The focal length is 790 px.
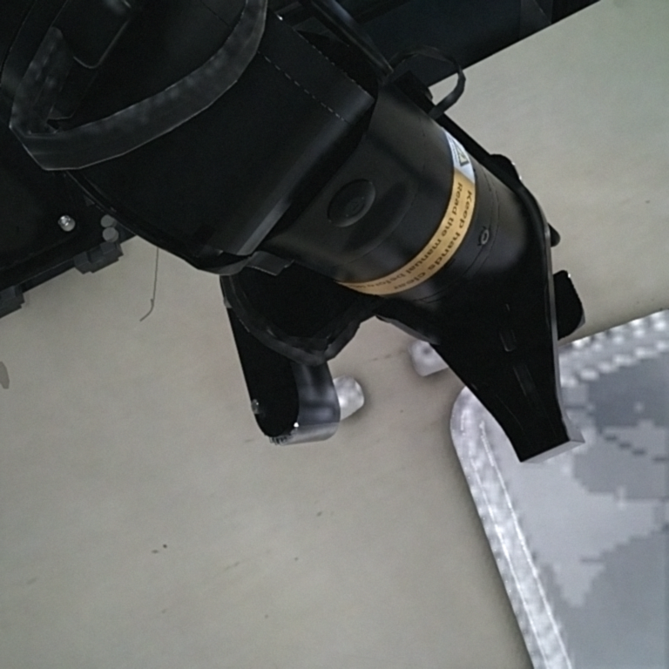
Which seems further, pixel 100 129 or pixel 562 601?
pixel 562 601

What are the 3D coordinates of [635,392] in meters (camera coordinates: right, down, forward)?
(0.158, 0.030, 0.413)

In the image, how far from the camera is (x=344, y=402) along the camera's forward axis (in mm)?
429

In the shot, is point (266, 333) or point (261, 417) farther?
point (261, 417)

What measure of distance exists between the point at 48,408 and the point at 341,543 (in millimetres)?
203

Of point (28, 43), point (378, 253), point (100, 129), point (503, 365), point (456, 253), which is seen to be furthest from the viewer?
point (503, 365)

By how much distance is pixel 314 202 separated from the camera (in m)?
0.19

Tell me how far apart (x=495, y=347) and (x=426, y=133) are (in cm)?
10.3

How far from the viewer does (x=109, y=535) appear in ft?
1.48

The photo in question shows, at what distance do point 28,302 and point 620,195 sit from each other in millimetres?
377

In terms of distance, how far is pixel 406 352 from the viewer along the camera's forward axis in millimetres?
451

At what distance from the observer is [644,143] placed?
463 mm

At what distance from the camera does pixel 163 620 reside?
429mm

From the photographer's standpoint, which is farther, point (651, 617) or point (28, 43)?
point (651, 617)

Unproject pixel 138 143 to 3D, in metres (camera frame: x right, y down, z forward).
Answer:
(-0.031, -0.030, 0.124)

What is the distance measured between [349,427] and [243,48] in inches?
13.05

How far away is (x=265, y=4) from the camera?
0.13 meters

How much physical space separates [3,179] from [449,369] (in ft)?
0.91

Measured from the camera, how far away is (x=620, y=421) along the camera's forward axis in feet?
1.34

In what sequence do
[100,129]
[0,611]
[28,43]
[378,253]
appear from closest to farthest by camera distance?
[100,129]
[28,43]
[378,253]
[0,611]

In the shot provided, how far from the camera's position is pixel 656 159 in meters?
0.46

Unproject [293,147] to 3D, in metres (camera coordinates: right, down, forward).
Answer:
(-0.009, -0.039, 0.164)

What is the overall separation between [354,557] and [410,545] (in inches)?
1.22
